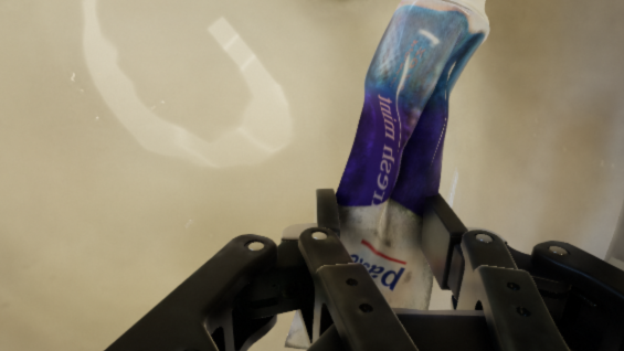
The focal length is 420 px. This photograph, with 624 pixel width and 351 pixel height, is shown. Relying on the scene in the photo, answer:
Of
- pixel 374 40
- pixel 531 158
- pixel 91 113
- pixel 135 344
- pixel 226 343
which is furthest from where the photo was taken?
pixel 374 40

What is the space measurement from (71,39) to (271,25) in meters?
0.12

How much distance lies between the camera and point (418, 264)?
16.6 cm

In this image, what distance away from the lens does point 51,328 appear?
22.0 centimetres

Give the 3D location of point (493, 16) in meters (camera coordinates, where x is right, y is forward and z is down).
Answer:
(0.106, 0.247, -0.093)

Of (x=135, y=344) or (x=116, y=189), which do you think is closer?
(x=135, y=344)

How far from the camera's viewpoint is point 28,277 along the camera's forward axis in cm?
22.7

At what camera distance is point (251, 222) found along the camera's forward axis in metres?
0.27

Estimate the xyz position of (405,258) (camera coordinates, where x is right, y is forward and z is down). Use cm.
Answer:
(3.6, 16.4, 3.2)

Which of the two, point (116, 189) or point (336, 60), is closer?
point (116, 189)

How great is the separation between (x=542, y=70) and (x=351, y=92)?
112 millimetres

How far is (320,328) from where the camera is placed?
102mm

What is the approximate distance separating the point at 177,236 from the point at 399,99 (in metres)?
0.18

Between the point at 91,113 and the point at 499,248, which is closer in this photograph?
the point at 499,248

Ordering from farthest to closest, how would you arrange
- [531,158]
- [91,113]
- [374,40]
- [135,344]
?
[374,40]
[91,113]
[531,158]
[135,344]

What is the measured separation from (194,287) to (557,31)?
20.4cm

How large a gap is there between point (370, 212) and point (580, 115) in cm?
11.8

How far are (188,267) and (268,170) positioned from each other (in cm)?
8.0

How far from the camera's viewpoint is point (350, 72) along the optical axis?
11.09 inches

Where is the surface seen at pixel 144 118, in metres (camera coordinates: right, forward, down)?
(-0.108, 0.266, -0.037)

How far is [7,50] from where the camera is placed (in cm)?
24.0

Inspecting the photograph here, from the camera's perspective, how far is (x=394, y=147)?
0.490ft

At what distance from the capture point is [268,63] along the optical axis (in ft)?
0.91
